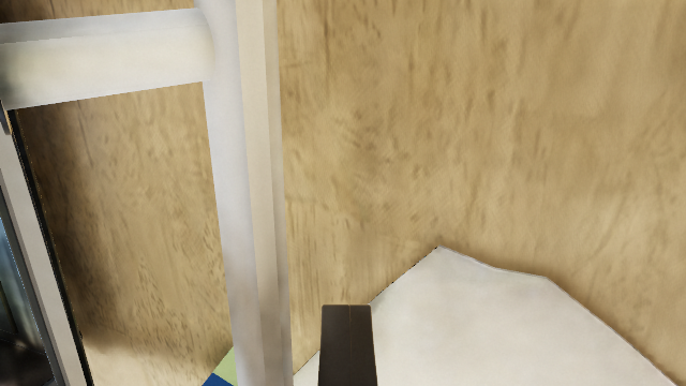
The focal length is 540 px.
The camera depth at the spot at pixel (594, 115) is 165 mm.
The spot at pixel (481, 292) appears at a camera distance of 203 mm.
The camera is separated from the spot at pixel (75, 263) by 295 mm.
The camera is separated from the spot at pixel (234, 261) by 109 mm.
The camera sees the spot at pixel (632, 149) at a depth of 165 mm.
The spot at pixel (481, 292) and the spot at pixel (139, 71) are 157 mm apart.
